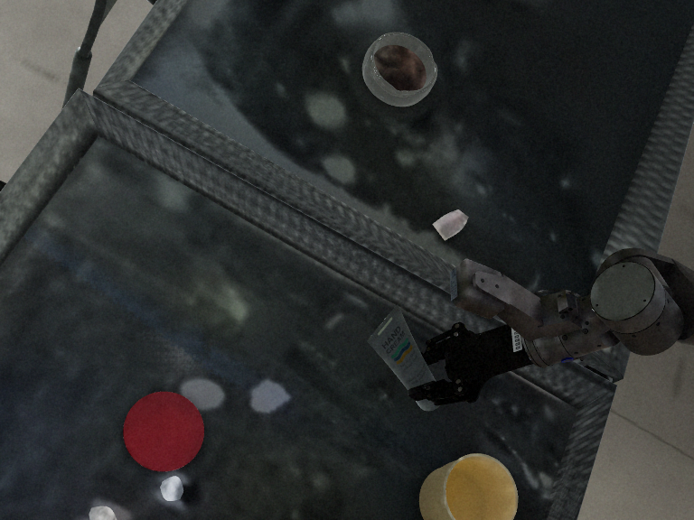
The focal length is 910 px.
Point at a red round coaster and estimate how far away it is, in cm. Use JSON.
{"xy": [150, 426], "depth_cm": 101.0}
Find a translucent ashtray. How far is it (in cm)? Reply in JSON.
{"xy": [405, 65], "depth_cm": 128.4}
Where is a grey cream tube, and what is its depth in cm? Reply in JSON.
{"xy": [398, 359], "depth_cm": 99.1}
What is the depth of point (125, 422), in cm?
100.3
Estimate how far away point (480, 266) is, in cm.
89.4
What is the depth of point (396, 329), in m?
0.98
